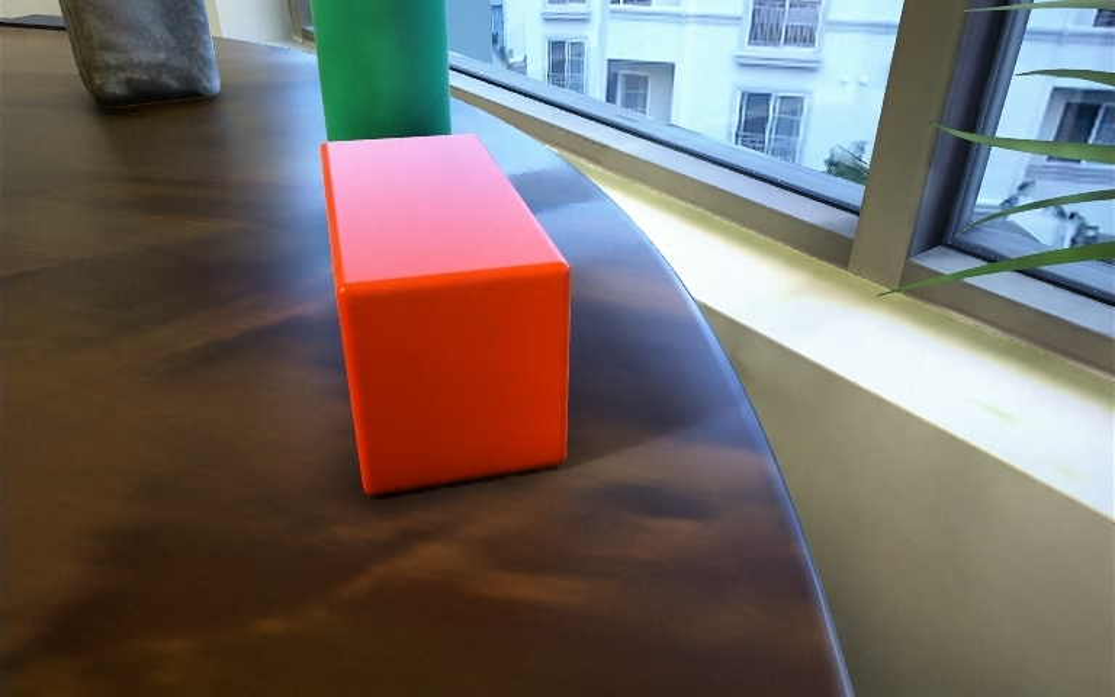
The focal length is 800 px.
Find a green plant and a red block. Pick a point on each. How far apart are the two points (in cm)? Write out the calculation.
Green plant: at (1088, 254), depth ≈ 29.9 cm
Red block: at (420, 325), depth ≈ 9.5 cm
Difference in the image plane ≈ 21.8 cm
Depth difference = 29.9 - 9.5 = 20.4 cm
Total distance = √(difference in the image plane² + depth difference²) = √(21.8² + 20.4²) = 29.9 cm
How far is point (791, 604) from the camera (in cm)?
9.3
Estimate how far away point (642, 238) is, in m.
0.186
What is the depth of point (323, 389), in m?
0.129
